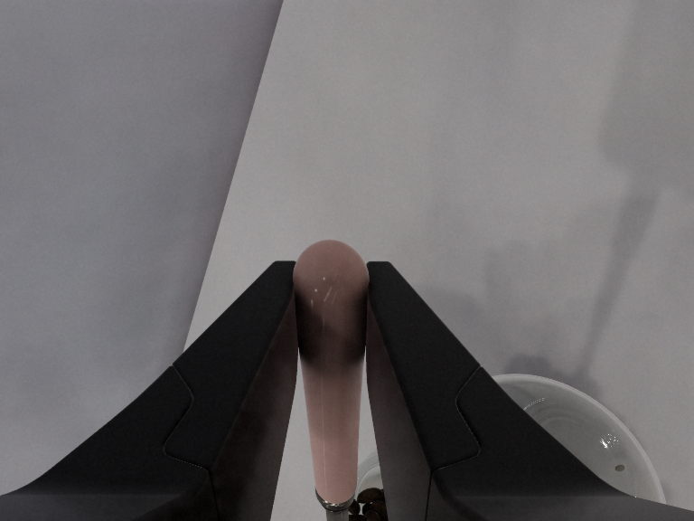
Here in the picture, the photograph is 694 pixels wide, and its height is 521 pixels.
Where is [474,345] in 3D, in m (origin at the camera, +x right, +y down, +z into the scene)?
(0.055, 0.037, 0.266)

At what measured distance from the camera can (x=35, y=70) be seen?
10.64 inches

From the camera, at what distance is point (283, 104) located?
12.77 inches

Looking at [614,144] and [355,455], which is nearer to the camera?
[355,455]

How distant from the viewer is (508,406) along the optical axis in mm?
67

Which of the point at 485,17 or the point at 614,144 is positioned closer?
the point at 614,144

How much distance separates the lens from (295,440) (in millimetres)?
433

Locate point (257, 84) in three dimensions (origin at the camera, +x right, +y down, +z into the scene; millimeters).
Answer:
(-53, -103, 360)

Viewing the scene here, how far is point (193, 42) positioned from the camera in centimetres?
30.9

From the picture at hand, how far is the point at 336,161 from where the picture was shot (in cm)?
30.3

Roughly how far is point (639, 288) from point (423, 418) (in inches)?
6.29

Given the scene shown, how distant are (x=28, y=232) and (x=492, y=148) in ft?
0.869

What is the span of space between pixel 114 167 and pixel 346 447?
11.03 inches

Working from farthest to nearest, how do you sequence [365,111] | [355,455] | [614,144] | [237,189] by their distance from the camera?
[237,189] → [365,111] → [614,144] → [355,455]

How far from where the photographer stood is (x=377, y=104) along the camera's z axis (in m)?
0.269

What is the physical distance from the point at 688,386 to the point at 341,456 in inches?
5.38

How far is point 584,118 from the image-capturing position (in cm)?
19.7
